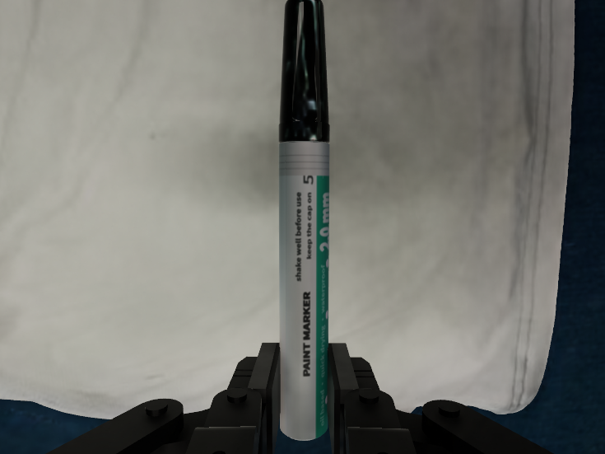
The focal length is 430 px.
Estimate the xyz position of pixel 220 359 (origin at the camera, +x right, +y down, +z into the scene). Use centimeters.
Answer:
(-5.1, 8.2, 26.8)

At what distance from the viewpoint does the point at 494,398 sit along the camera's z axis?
26.7 cm

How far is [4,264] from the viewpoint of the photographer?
265 mm

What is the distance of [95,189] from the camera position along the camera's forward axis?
258 millimetres

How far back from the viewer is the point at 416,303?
0.263 meters

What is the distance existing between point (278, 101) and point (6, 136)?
16.2 centimetres

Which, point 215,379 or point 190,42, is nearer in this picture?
point 190,42

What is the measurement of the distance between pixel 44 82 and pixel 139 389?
0.192 metres

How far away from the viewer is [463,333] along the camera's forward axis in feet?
0.861

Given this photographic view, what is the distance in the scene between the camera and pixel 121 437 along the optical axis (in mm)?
91

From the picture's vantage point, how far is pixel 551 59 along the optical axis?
0.822 ft

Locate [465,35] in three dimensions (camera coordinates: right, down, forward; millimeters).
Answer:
(93, -109, 246)

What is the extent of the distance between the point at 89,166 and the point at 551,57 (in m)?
0.279

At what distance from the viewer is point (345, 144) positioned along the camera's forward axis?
0.833ft

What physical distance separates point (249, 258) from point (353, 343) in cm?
8.2

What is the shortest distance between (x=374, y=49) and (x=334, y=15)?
3.0 centimetres

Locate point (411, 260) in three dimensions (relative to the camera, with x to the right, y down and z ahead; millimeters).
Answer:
(66, 20, 259)

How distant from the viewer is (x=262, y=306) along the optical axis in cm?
26.4

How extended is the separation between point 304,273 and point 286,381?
37 millimetres
